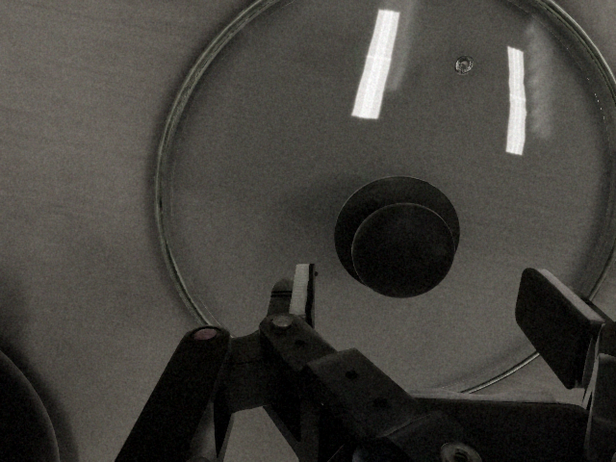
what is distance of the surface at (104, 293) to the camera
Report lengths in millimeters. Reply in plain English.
The estimated depth of the surface at (104, 293) from the camera is 270 millimeters.
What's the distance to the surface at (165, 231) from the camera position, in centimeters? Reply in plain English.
The surface at (165, 231) lies at roughly 24.5 centimeters from the camera.
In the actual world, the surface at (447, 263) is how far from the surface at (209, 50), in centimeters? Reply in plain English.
distance from the surface at (447, 263) to the surface at (209, 50) is roughly 14.4 centimeters
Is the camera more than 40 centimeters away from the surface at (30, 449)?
No
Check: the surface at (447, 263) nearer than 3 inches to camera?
No
